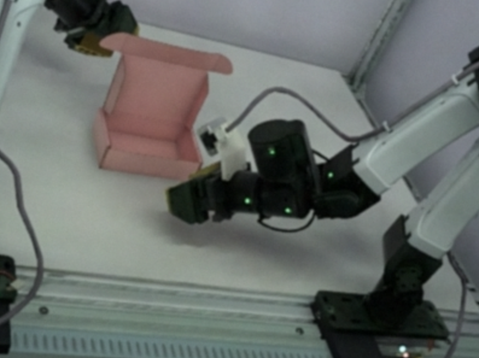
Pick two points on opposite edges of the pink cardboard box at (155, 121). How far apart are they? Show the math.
True size ~ 19.6 cm
Edge pixels: (148, 175), (167, 44)
Size in pixels = sqrt((167 - 148)**2 + (175 - 44)**2) = 132 px
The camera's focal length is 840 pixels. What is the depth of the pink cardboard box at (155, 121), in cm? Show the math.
Distance from the camera = focal length * true size / size in pixels = 840 * 19.6 / 132 = 124.7 cm
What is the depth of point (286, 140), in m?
1.02
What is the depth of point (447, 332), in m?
1.21
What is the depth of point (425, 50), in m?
1.72
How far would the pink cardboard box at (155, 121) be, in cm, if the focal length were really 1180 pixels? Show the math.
Distance from the camera = focal length * true size / size in pixels = 1180 * 19.6 / 132 = 175.2 cm
